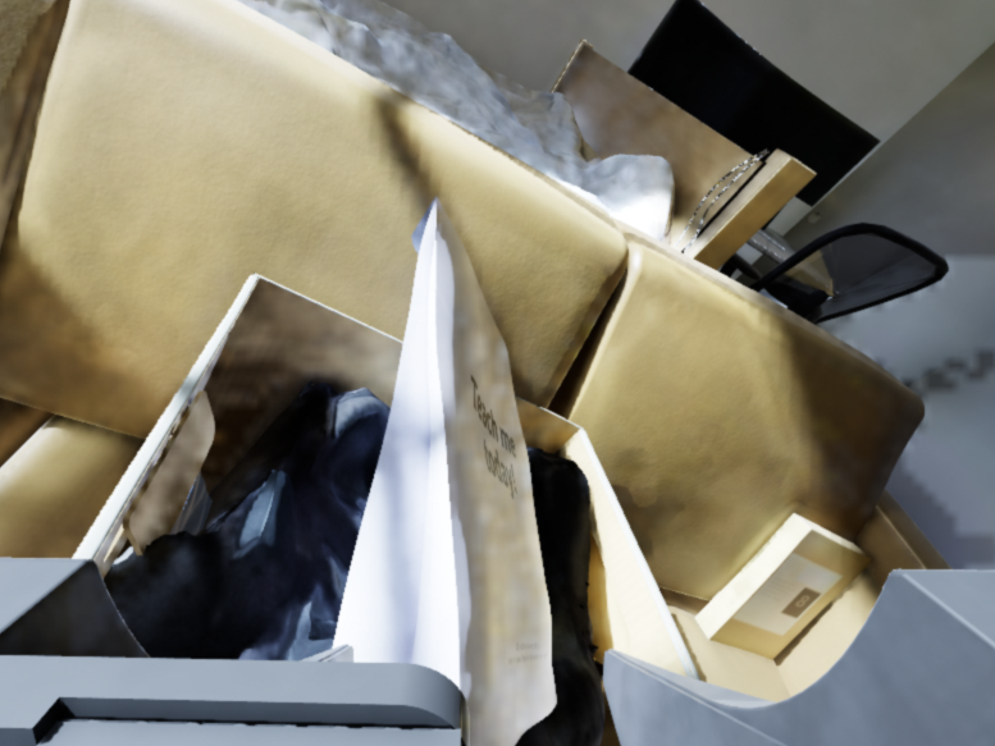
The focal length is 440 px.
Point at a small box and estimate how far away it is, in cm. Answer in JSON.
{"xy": [774, 585], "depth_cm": 65.2}
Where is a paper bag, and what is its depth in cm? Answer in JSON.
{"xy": [453, 439], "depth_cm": 23.0}
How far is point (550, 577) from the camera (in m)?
0.397
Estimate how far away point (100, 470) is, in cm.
44.3
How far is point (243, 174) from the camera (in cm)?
40.3
